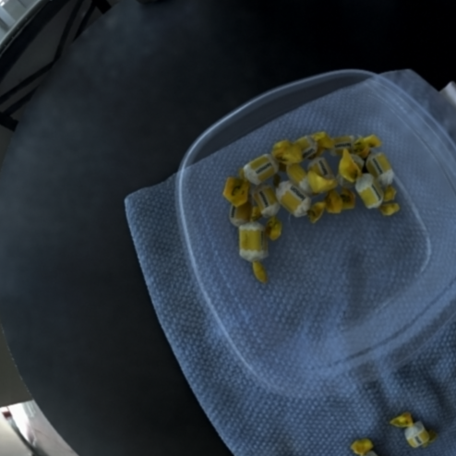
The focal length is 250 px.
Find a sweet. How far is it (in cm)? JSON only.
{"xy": [288, 193], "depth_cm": 16.7}
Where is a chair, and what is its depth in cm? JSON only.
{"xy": [20, 42], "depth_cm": 36.5}
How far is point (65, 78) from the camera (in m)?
0.355
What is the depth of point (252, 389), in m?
0.141
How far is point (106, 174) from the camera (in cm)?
24.1
